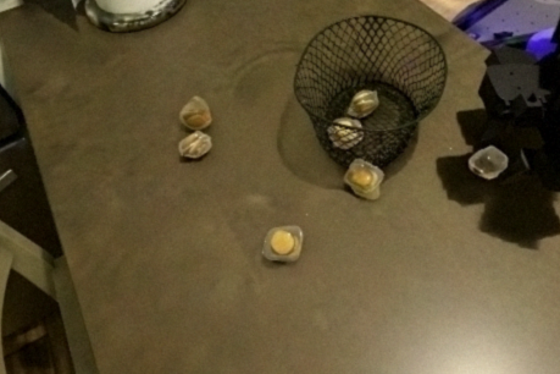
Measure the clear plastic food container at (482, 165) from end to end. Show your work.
Actual size ≈ 4.0 cm
Edges: (476, 174), (500, 150)
Apparent size = √((500 − 476)² + (174 − 150)²) = 34 px
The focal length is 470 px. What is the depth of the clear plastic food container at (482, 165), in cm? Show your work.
Distance = focal length × actual size / apparent size = 470 × 4.0 / 34 = 55.3 cm
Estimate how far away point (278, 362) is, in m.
0.45
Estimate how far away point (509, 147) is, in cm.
59.9
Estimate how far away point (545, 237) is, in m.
0.52
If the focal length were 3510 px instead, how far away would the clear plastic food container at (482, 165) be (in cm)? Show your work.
Distance = focal length × actual size / apparent size = 3510 × 4.0 / 34 = 412.9 cm
